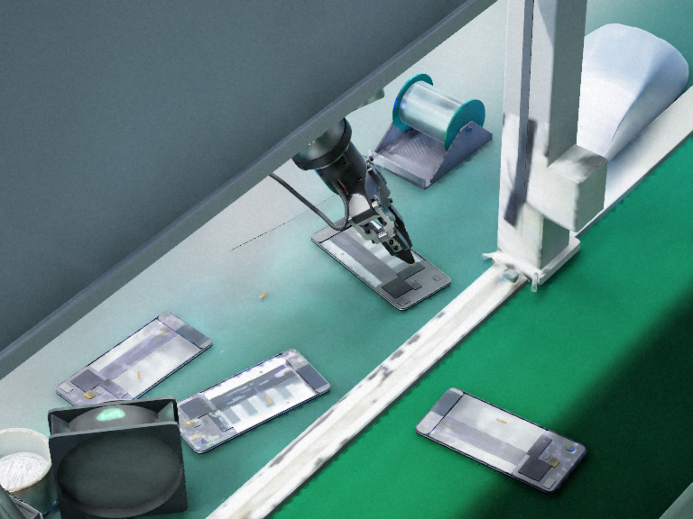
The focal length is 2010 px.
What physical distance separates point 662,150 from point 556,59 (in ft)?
1.274

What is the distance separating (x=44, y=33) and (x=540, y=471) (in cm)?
78.3

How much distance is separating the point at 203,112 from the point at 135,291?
2.007ft

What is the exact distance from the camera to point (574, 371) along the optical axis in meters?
2.101

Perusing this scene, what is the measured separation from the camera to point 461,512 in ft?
6.428

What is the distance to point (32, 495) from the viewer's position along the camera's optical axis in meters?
1.928

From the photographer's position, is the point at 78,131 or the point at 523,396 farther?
the point at 523,396

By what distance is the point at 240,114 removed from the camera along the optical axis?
1.666 m

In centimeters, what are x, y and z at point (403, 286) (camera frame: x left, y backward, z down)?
(-6.2, -219.0, 2.9)

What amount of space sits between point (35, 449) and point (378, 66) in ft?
1.721

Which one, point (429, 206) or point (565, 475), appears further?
point (429, 206)

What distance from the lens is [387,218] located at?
210.4 centimetres

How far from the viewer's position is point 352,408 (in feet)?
6.746

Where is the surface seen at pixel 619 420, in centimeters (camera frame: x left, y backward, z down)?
(-27.8, -204.7, 16.4)

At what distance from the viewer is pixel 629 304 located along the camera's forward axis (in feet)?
7.143

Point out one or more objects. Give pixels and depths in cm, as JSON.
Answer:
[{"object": "black fan", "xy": [130, 474], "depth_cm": 193.0}, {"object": "spool holder", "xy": [438, 145], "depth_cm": 237.9}, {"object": "white post", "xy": [533, 220], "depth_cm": 215.9}]

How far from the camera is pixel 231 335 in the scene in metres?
2.147

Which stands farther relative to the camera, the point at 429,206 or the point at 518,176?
the point at 429,206
